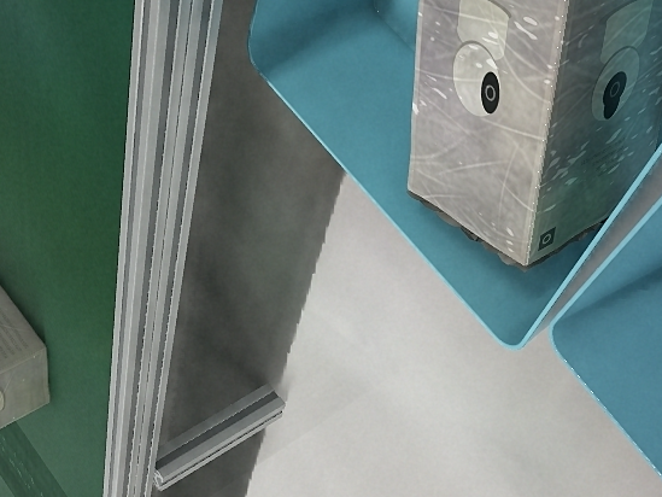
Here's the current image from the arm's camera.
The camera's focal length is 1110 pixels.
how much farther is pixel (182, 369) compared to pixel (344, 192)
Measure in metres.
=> Approximately 0.405 m.
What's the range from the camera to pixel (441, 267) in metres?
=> Approximately 0.593 m.
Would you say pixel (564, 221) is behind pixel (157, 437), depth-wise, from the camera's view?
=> No.
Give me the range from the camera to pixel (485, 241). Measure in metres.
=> Approximately 0.552 m.
